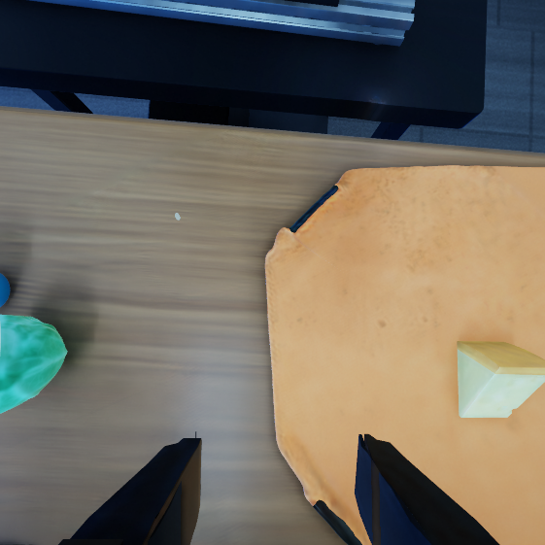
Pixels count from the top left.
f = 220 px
From where the picture was taken, the halved toy vegetable at (17, 366) is about 120 mm away.
From where the picture was taken, the cheese wedge at (499, 365) is about 139 mm away.
From where the picture was taken, the surface at (206, 53) is about 217 mm away.
From where the picture was taken, the surface at (286, 288) is about 171 mm away.
From where the picture was taken, the surface at (495, 380) is about 143 mm away.
